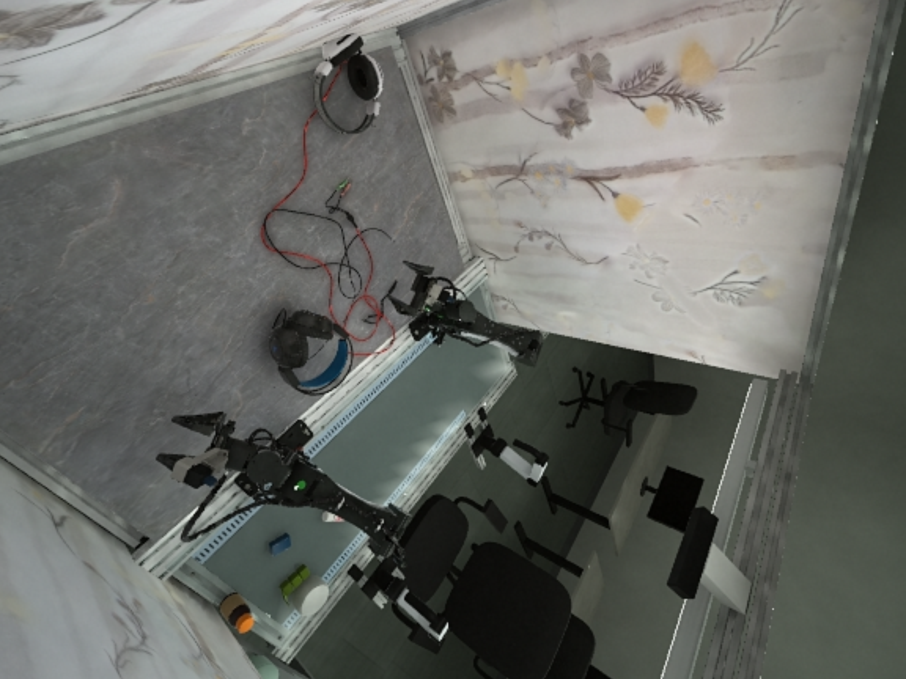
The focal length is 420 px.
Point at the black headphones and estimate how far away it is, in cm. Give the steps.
Location: (285, 354)
Endpoints: (292, 386), (327, 316)
Size in the image = sqrt((327 - 292)^2 + (386 - 316)^2) = 78 px
Real size: about 18.2 cm
Distance = focal length * real size / size in the image = 420 * 18.2 / 78 = 98.0 cm
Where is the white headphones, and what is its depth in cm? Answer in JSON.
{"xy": [360, 71], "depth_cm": 102.8}
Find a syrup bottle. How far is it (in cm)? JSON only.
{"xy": [239, 613], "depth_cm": 97.9}
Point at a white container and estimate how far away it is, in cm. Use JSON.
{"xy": [313, 594], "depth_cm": 115.1}
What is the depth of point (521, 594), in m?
2.062
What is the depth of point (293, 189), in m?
0.994
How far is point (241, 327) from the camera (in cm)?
95.4
